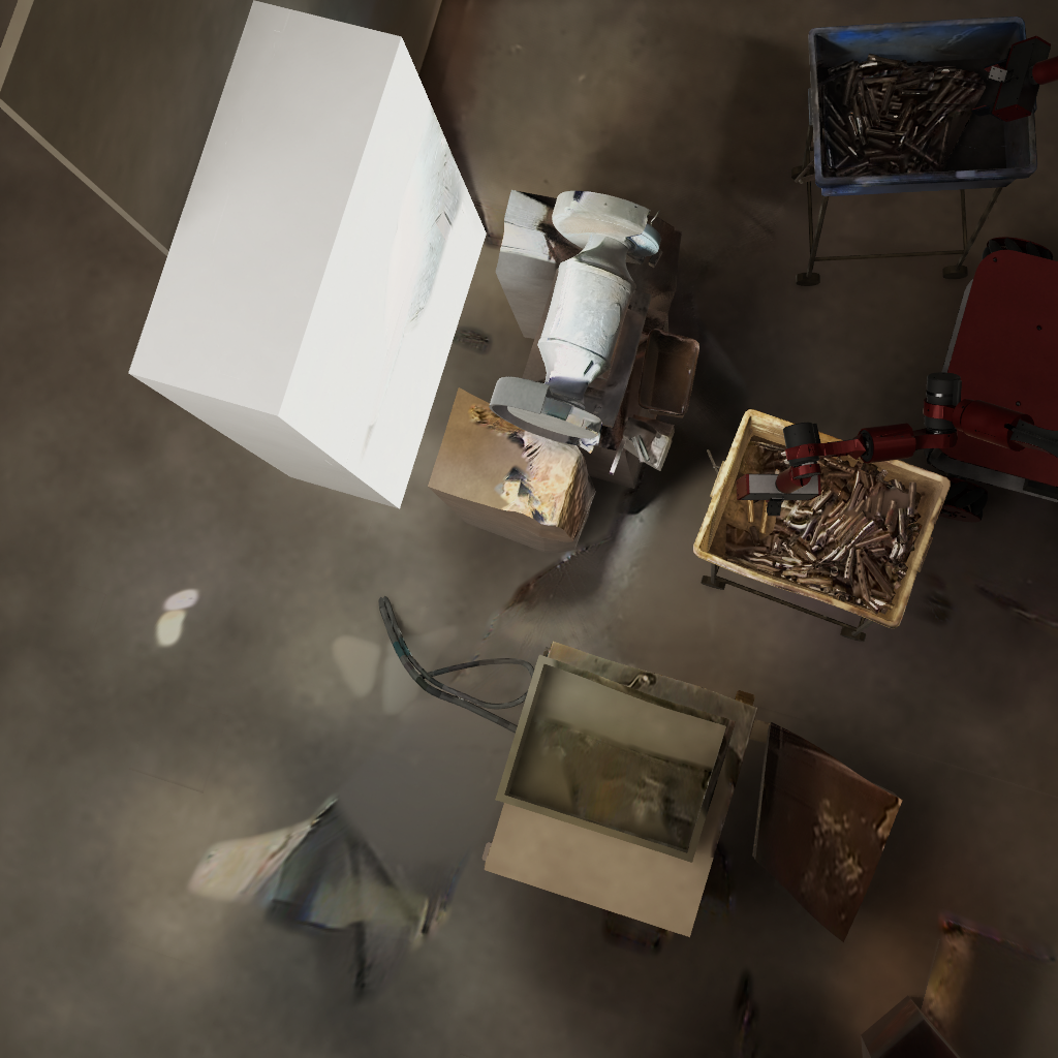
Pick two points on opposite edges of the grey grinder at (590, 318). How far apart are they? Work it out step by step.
True span ≈ 15.6 cm
Opposite edges: (550, 305), (620, 328)
Span in pixels = sqrt((620 - 550)^2 + (328 - 305)^2) = 74 px
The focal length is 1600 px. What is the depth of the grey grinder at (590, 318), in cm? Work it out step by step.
Depth = focal length * true span / span in pixels = 1600 * 15.6 / 74 = 337.3 cm
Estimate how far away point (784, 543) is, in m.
3.540
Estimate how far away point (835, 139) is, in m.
3.565
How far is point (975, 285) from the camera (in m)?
3.917
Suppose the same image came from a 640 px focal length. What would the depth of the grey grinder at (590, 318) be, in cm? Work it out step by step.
Depth = focal length * true span / span in pixels = 640 * 15.6 / 74 = 134.9 cm
